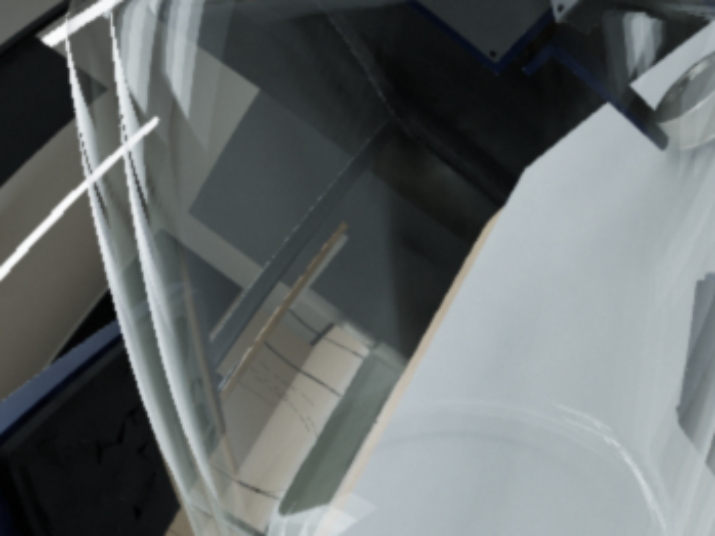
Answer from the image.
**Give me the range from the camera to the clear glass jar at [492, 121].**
Roughly 2.9 centimeters.

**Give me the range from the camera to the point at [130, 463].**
Roughly 6.5 centimeters.

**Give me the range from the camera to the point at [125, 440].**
Roughly 6.5 centimeters.

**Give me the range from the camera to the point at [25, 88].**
Roughly 115.3 centimeters.

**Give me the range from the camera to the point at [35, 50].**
Roughly 119.7 centimeters.

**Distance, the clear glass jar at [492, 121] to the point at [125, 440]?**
Roughly 5.6 centimeters.

